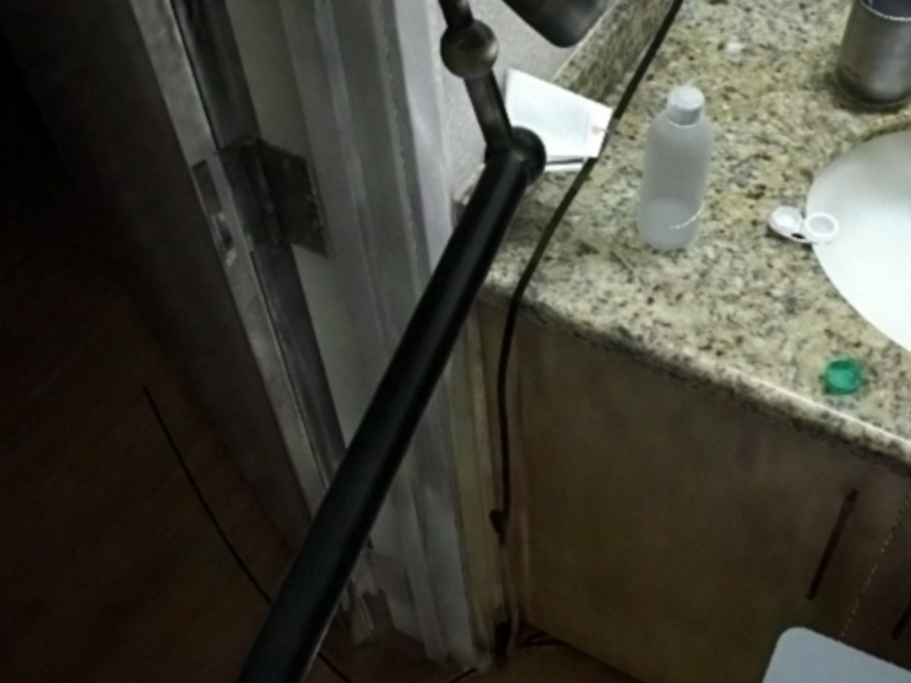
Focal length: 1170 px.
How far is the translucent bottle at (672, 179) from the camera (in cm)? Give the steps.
Real size ≈ 5.6 cm
Edges: (642, 175), (705, 184)
Apparent size = sqrt((705 - 642)^2 + (184 - 175)^2) = 64 px
Depth = focal length * real size / apparent size = 1170 * 5.6 / 64 = 102.4 cm
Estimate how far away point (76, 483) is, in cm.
190.1
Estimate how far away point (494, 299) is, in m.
1.06
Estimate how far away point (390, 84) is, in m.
0.83
